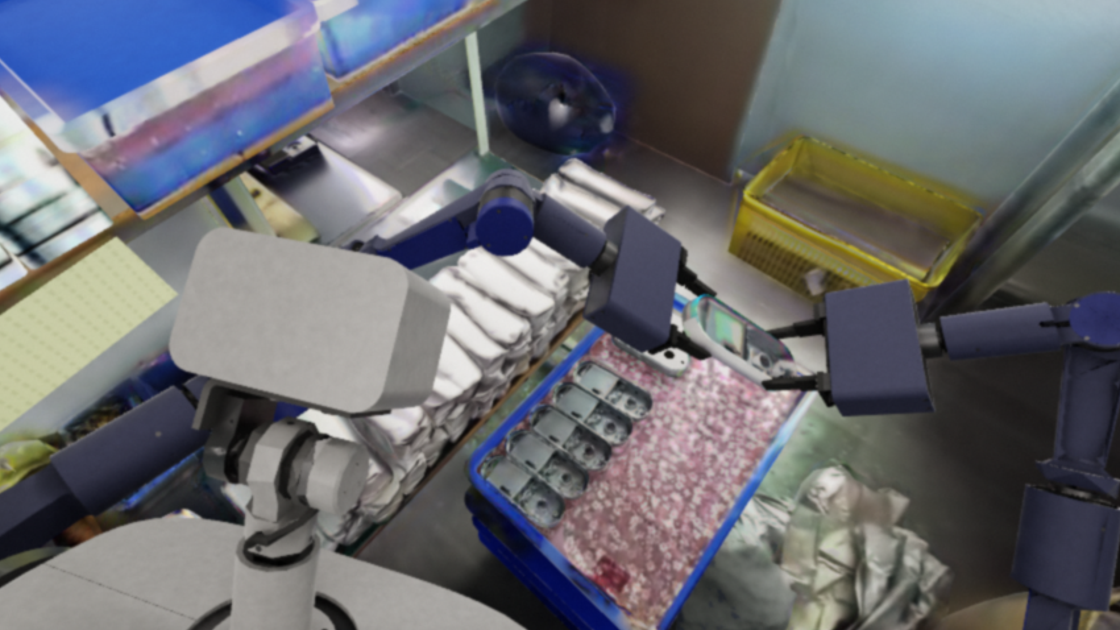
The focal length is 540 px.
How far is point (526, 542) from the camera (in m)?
1.084
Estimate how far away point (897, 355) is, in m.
0.564
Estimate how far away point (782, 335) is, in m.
0.687
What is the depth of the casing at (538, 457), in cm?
100.7
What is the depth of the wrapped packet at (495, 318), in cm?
96.6
